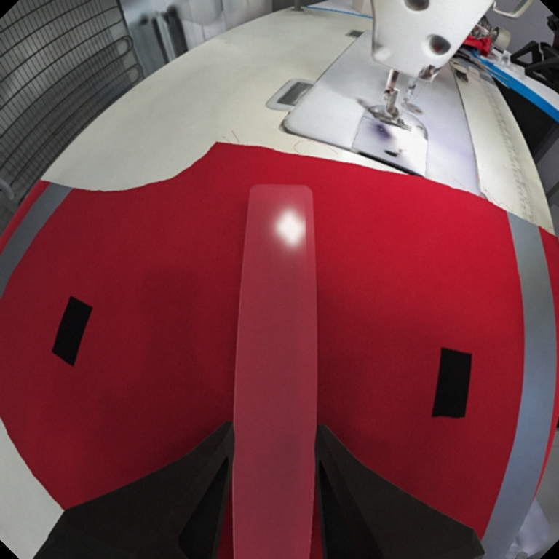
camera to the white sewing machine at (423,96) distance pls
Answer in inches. 9.0 inches
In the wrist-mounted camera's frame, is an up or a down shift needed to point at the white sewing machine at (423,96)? up
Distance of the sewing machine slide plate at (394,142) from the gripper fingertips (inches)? 8.8 inches
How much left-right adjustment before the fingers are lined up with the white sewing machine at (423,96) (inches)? right by 6.7 inches
